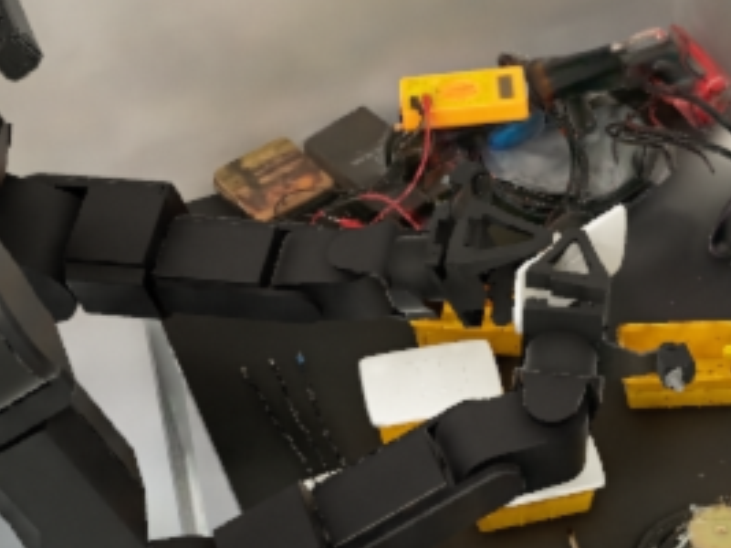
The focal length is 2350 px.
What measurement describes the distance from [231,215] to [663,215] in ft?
1.391

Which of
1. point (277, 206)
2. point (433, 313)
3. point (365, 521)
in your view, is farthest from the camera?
point (277, 206)

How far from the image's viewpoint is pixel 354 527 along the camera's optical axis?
1.781m

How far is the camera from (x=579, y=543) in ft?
6.586

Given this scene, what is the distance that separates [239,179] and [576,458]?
2.112 ft

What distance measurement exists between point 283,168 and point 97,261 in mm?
332

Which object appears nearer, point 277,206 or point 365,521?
point 365,521

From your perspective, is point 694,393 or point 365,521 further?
point 694,393

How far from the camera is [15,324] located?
60.23 inches

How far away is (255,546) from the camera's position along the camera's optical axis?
5.874ft

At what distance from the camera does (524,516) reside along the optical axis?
2.017 metres

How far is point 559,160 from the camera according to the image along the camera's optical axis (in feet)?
7.628

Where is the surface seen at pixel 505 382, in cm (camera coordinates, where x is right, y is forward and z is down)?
(12.7, 214.3, 9.8)

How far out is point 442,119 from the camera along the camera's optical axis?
2.278 meters

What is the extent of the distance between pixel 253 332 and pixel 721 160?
50.6 centimetres

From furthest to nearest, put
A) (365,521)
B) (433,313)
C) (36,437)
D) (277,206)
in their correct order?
(277,206)
(433,313)
(365,521)
(36,437)

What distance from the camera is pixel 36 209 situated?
2.100m

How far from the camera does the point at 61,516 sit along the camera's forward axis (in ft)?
5.460

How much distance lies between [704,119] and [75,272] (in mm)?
672

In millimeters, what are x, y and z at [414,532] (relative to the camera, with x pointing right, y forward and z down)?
(37, 1782, 195)

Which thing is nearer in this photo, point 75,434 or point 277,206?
point 75,434

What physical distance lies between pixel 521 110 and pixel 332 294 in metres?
0.366

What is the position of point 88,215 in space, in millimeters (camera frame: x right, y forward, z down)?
(-243, 2088, -52)
